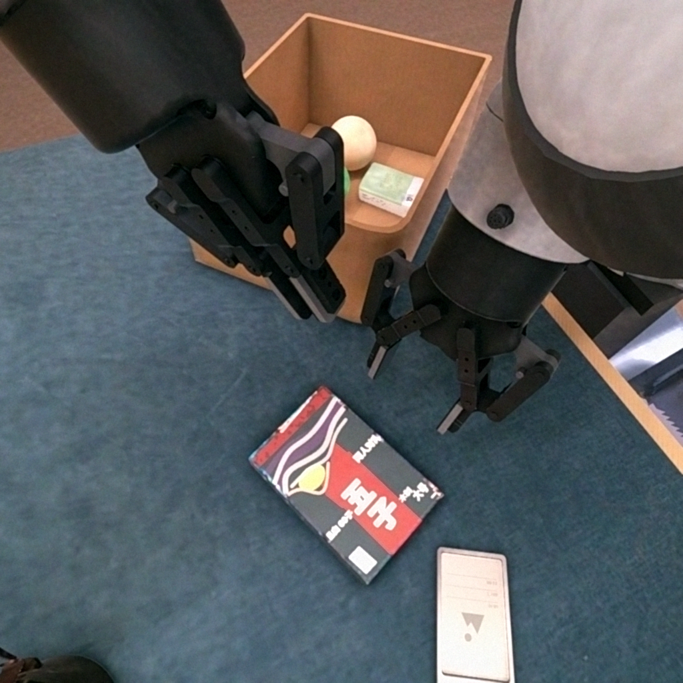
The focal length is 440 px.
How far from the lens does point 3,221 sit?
0.524m

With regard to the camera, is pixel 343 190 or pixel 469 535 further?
pixel 469 535

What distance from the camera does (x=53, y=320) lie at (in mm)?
459

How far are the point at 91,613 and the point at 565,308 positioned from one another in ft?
1.963

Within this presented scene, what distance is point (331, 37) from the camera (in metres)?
0.529

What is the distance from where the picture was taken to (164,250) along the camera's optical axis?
512 mm

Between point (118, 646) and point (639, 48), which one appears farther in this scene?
point (118, 646)

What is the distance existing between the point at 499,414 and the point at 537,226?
0.140 metres

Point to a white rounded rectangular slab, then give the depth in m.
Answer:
(488, 645), 0.331 m

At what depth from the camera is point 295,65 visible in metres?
0.535

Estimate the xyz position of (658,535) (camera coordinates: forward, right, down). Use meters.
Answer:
(0.378, 0.270, 0.166)

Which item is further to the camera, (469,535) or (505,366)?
(505,366)

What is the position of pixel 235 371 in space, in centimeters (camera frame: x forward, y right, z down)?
(43.9, -10.5, 3.0)

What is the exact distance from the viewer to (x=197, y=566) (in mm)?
352

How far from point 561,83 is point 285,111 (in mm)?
538

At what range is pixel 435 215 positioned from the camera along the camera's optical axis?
0.557 metres

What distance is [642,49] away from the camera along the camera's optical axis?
0.241 feet

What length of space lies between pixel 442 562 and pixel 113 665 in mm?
254
